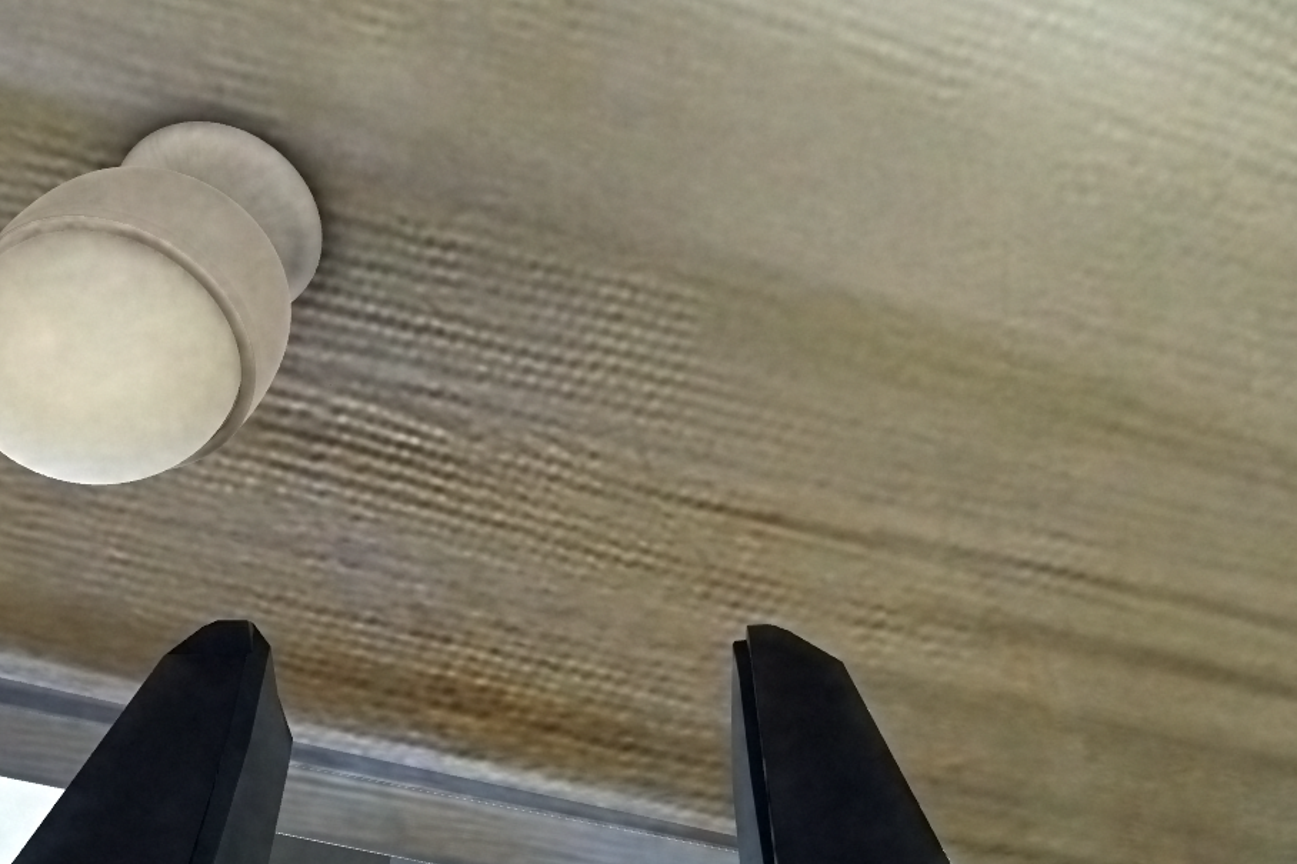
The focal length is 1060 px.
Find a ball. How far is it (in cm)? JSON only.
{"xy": [152, 364], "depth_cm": 15.6}
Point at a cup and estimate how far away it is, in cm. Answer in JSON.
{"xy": [213, 172], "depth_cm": 20.8}
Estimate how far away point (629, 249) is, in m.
0.221
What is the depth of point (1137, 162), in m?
0.208
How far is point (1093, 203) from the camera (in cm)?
21.2
